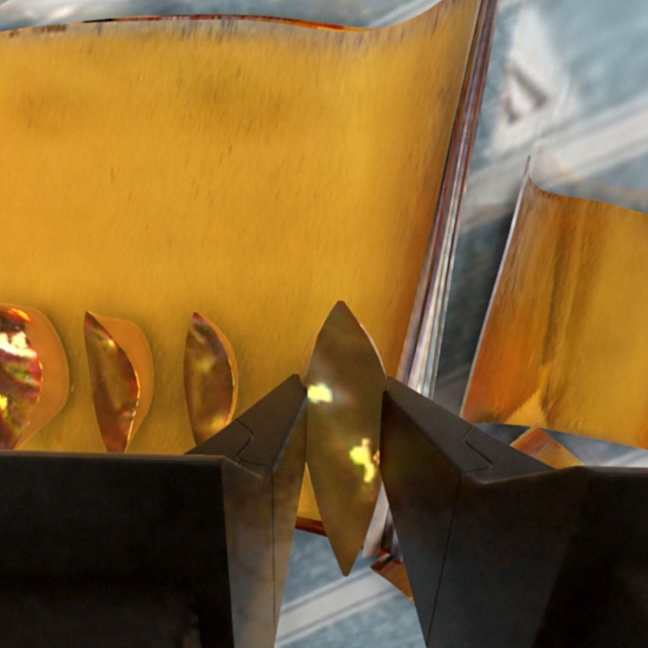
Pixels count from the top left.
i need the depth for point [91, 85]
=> Approx. 191 millimeters
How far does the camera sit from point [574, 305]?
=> Approx. 212 millimeters
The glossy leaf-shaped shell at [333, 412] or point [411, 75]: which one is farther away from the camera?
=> Point [411, 75]
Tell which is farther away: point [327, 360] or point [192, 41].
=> Point [192, 41]
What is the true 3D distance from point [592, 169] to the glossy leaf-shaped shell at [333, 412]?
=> Approx. 187 millimeters
